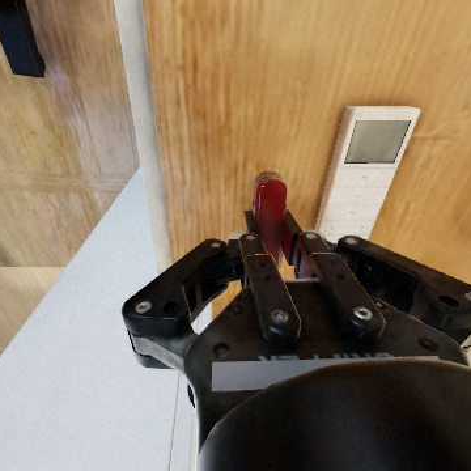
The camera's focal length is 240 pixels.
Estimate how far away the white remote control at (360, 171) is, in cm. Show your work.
True size ≈ 4.4 cm
Opposite edges: (331, 164), (392, 179)
Apparent size = sqrt((392 - 331)^2 + (179 - 164)^2) = 63 px
Depth = focal length * true size / apparent size = 240 * 4.4 / 63 = 16.8 cm
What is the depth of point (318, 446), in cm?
3.3
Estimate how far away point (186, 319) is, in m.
0.082
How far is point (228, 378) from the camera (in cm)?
6.3
